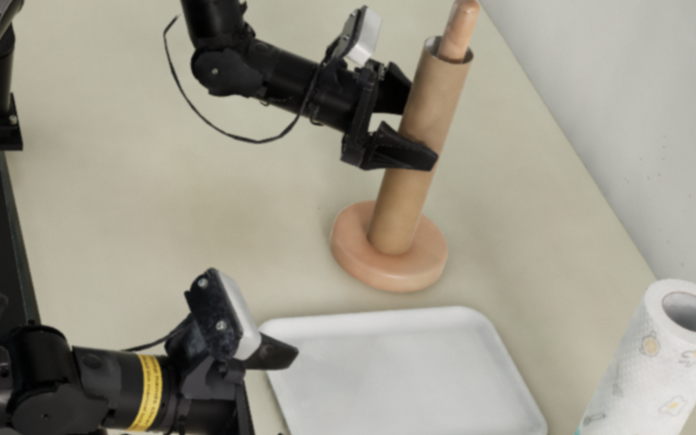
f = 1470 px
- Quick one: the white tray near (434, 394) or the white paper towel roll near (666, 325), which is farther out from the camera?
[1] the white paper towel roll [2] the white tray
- 2
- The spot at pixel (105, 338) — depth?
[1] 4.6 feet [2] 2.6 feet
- 1
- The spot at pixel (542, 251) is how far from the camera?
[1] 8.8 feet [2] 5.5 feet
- 2
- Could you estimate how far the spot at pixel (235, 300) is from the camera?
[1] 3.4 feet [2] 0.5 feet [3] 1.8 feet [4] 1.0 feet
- 1
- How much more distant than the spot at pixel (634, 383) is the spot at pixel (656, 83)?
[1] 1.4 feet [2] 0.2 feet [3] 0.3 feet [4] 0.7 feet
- 1
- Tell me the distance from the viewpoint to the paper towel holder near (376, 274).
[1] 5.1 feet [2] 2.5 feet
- 1
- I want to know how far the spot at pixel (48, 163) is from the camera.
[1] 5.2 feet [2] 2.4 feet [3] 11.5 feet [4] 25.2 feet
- 1
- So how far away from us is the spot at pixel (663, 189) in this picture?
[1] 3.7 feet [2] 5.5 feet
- 2
